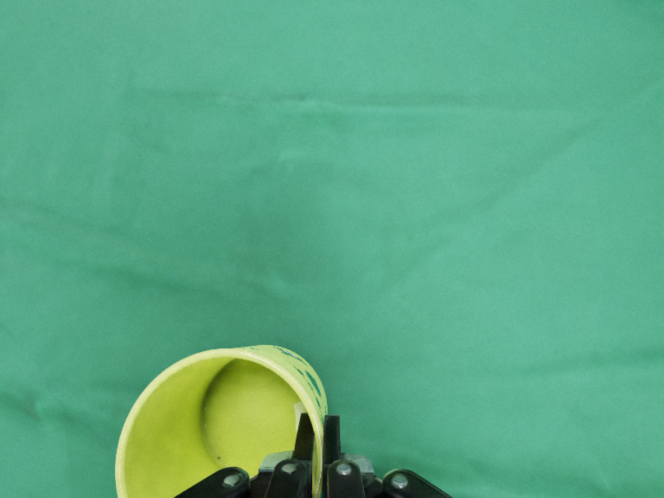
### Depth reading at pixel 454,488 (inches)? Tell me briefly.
10.0 inches.

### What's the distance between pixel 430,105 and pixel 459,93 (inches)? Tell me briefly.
1.3 inches

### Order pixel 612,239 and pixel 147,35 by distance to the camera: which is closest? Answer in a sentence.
It looks like pixel 612,239 is nearer.

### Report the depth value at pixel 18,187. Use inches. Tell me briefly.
About 12.4 inches from the camera.

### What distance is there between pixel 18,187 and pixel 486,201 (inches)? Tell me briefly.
approx 15.2 inches

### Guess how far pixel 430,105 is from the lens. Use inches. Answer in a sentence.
That's 12.7 inches.

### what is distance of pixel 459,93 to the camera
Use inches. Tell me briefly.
Around 13.0 inches.

